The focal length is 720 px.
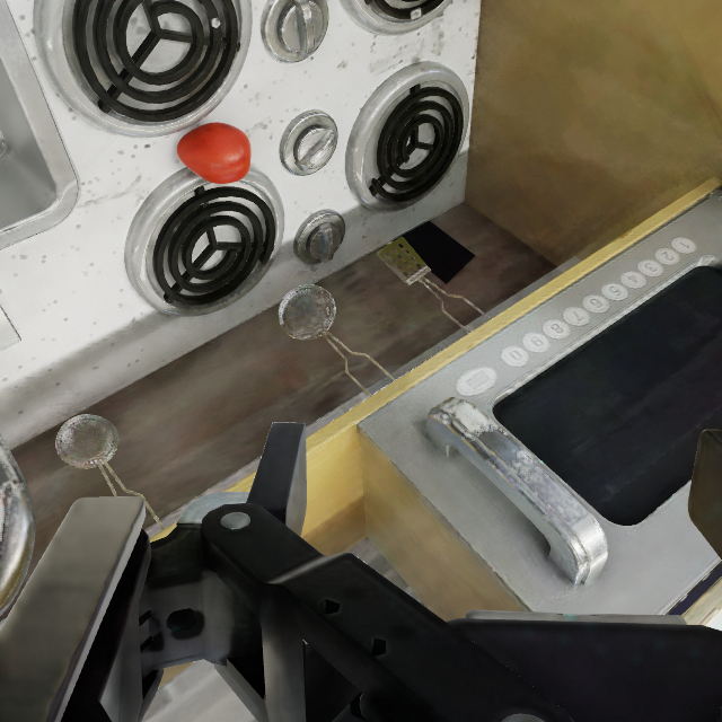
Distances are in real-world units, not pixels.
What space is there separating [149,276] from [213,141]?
0.394 feet

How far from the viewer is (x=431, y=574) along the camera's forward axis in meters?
0.406

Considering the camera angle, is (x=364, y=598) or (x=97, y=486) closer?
(x=364, y=598)

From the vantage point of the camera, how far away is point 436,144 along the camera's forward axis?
2.093 ft

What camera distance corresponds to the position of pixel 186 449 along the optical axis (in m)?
0.563

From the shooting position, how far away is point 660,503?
1.154 ft

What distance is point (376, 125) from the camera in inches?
23.24

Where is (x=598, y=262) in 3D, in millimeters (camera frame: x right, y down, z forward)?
(148, -61, 447)

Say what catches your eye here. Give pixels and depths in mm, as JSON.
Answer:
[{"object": "hob knob", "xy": [295, 32], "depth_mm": 483}, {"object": "hanging utensil", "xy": [315, 318], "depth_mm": 569}, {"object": "red toy tomato", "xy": [212, 160], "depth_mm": 480}]

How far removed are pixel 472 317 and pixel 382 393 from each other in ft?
0.890

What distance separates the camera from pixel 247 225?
569mm

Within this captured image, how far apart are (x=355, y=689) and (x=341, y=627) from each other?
23mm

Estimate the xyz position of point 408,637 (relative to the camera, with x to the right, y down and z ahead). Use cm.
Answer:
(0.5, 3.2, 8.2)

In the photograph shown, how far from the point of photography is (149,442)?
568mm

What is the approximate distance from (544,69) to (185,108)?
28.9 cm

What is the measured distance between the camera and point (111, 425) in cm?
50.7

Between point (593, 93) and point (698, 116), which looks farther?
point (593, 93)

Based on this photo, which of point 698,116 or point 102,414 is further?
point 102,414
